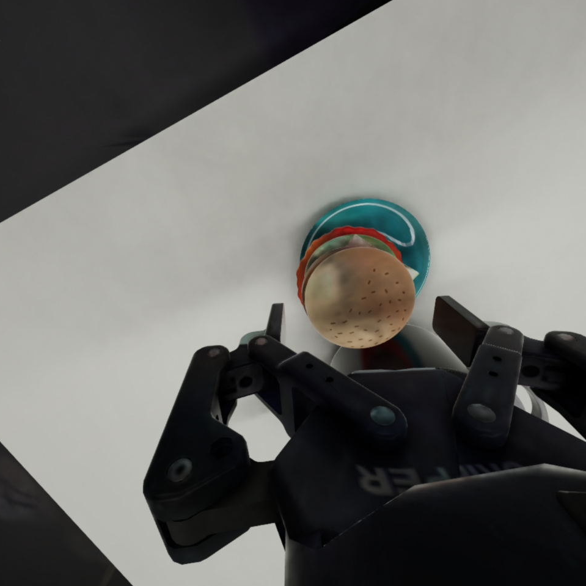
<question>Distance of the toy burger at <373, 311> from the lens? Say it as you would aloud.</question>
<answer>One hundred fifty-five millimetres</answer>
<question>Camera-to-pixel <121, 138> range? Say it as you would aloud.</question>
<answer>Nine hundred twenty-four millimetres</answer>
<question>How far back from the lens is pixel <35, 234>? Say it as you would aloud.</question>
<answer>Two hundred twenty-eight millimetres</answer>
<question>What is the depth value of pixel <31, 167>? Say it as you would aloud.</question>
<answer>Nine hundred seventy-one millimetres</answer>
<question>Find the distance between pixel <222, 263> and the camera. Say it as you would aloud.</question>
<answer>Two hundred twenty-seven millimetres</answer>
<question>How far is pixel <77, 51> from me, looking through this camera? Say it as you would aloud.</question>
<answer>Eight hundred fifty-one millimetres</answer>
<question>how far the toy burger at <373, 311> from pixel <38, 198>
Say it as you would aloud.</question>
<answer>One thousand three hundred forty-three millimetres</answer>
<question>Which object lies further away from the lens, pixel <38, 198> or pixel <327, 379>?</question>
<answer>Pixel <38, 198></answer>
